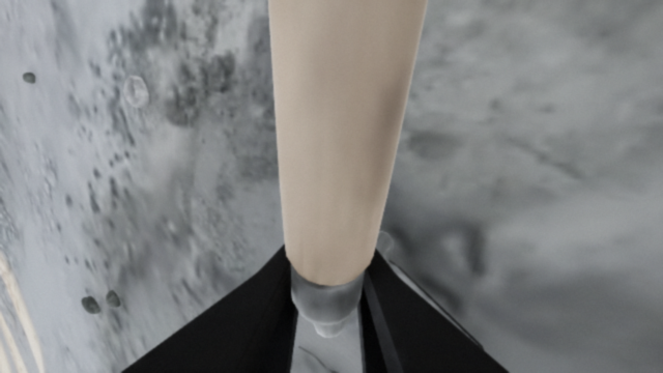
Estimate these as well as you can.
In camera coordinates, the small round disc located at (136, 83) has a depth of 232 mm.
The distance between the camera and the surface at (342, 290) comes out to 80 mm.
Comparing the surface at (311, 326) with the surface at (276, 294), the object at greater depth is the surface at (311, 326).
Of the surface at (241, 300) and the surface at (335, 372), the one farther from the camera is the surface at (335, 372).
